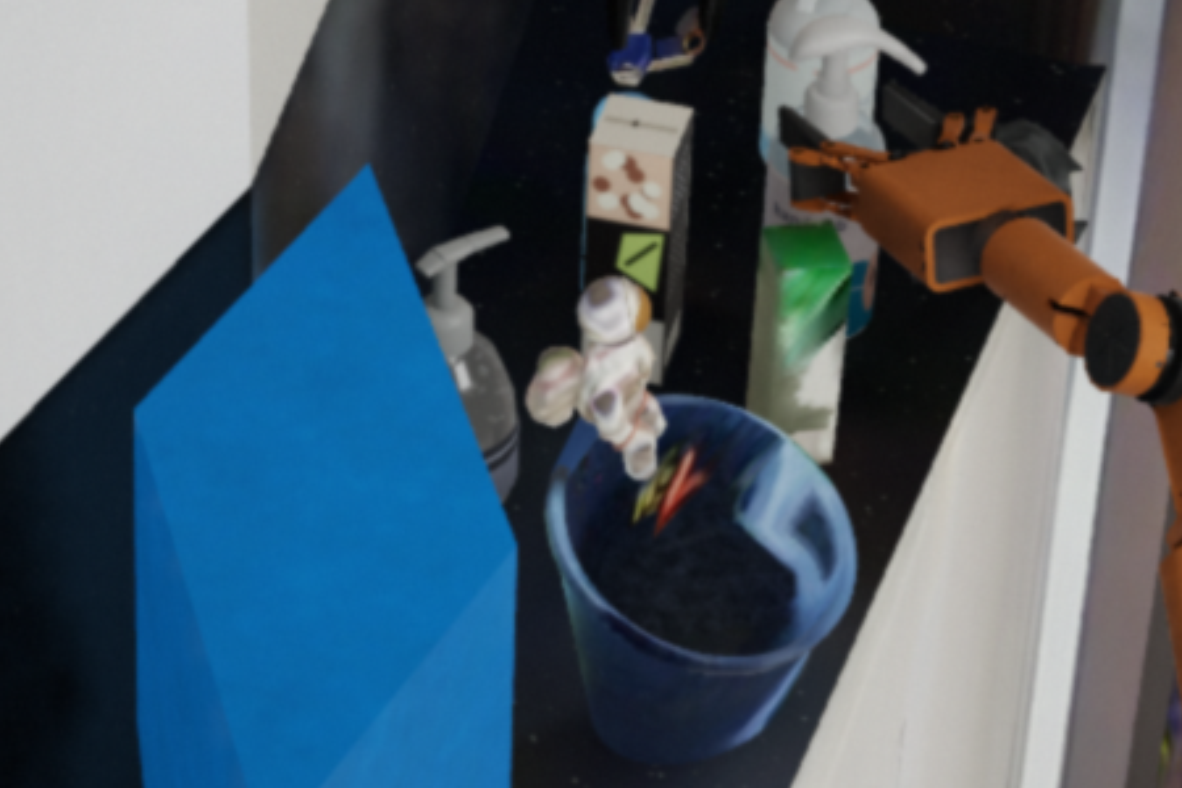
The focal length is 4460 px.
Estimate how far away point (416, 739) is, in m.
1.796
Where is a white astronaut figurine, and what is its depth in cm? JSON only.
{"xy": [592, 376], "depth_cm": 216.8}
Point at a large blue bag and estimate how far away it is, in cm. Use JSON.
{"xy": [342, 681], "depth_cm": 176.3}
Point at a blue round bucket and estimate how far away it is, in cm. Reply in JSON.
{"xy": [700, 623], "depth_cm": 226.1}
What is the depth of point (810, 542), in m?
2.303
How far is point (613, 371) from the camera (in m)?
2.162
